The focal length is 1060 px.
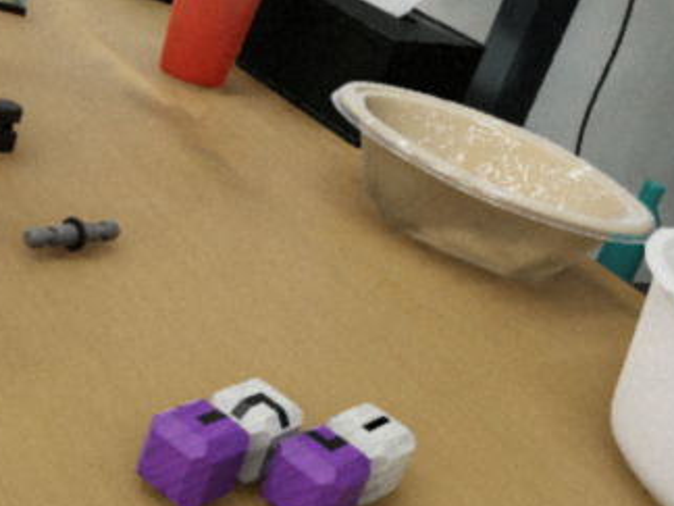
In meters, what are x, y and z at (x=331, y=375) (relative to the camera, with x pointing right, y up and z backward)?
(-0.002, -0.056, -0.480)

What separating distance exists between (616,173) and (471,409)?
3.179ft

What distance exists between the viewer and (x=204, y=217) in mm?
596

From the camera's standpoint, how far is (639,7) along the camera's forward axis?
1.261 meters

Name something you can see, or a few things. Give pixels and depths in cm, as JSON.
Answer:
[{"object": "beige bowl", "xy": [552, 200], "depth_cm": 72.3}, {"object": "purple white blocks", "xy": [219, 444], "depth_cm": 34.7}]

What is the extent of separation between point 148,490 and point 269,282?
20.3 cm

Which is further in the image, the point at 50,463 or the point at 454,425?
the point at 454,425

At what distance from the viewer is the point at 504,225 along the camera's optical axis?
0.636 m

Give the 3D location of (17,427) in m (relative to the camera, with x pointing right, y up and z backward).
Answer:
(-0.111, -0.061, -0.364)

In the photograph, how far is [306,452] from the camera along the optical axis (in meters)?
0.361

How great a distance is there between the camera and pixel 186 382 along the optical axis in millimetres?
430

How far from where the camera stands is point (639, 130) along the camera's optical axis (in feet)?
4.535

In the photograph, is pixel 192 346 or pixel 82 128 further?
pixel 82 128

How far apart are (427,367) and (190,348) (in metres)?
0.128

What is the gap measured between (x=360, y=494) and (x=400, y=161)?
0.312 metres

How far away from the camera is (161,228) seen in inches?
22.11

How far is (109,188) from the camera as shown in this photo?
0.586m

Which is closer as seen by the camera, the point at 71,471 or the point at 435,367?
the point at 71,471
